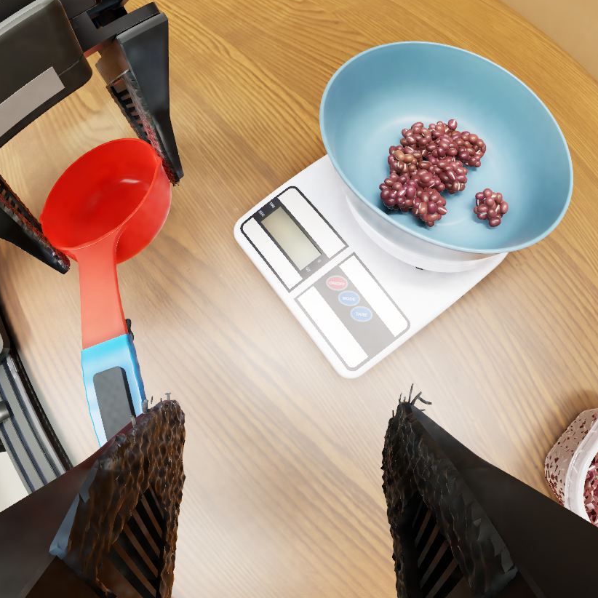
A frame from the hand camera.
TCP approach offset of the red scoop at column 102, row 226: 0.104 m
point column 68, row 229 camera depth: 0.168 m
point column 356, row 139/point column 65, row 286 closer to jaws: Point column 356, row 139
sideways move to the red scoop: Left 0.097 m
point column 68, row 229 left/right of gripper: Left
